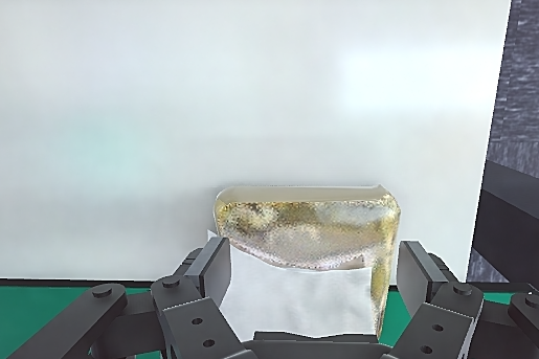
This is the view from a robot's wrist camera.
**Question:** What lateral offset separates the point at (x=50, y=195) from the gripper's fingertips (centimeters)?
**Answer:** left: 20.2 cm

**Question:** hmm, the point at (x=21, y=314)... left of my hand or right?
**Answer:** left

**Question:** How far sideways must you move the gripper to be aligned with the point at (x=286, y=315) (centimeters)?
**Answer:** left: 1.8 cm

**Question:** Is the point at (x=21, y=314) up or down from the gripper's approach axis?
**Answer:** down

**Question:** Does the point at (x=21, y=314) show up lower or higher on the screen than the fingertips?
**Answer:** lower

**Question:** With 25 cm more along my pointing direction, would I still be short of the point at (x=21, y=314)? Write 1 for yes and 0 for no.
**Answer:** 0

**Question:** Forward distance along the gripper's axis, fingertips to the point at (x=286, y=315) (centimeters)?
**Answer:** 7.3 cm

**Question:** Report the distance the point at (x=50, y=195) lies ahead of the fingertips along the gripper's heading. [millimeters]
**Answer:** 116 mm

